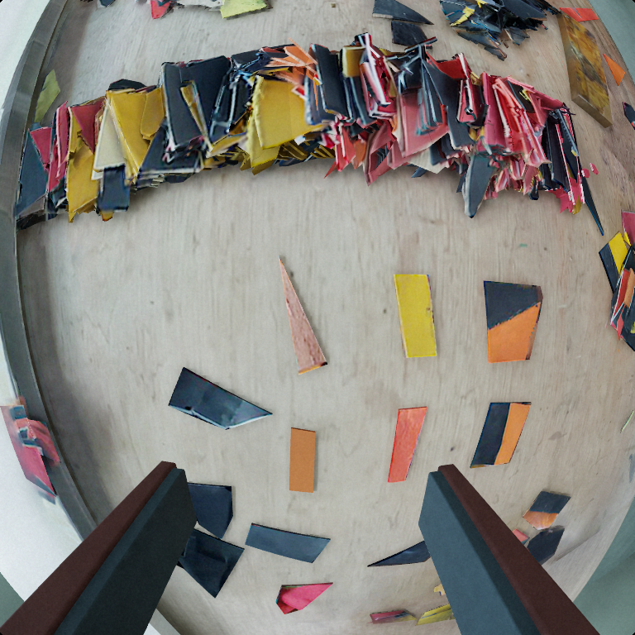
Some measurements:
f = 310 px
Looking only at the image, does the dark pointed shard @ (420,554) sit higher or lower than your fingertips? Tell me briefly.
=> In the image, the dark pointed shard @ (420,554) appears lower than the fingertips.
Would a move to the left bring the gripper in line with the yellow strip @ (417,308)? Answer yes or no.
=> No
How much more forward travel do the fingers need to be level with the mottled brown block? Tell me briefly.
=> Approximately 4.1 inches.
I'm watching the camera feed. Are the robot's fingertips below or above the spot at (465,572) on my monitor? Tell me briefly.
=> The robot's fingertips appear above the spot at (465,572) in the 2D image.
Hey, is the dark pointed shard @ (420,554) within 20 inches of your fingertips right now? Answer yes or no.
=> Yes
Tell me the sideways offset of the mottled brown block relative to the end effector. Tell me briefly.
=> Approximately 9.9 inches right.
